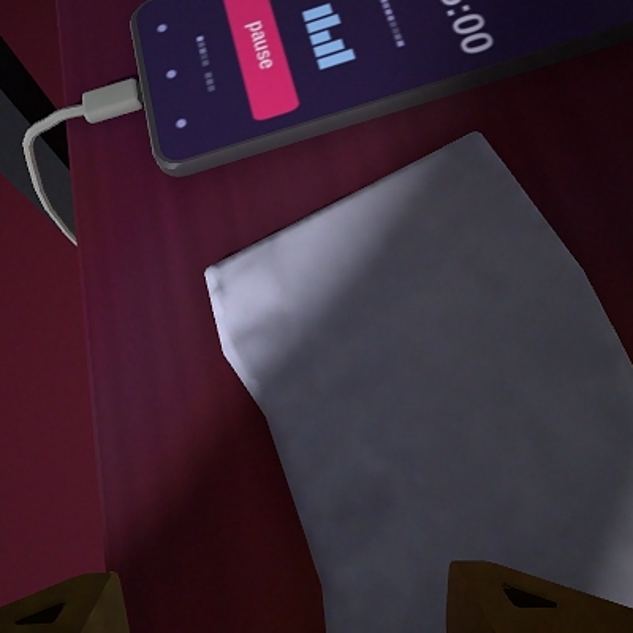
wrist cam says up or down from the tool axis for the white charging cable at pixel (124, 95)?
Up.
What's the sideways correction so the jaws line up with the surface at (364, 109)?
0.028 meters right.
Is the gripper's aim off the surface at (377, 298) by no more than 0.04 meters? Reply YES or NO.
YES.
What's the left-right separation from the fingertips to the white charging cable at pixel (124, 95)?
0.051 meters left.
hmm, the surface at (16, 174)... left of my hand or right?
Left.
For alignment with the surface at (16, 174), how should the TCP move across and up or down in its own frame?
0.174 meters left, then 0.044 meters down.
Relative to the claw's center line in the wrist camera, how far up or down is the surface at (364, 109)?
0.038 meters up.
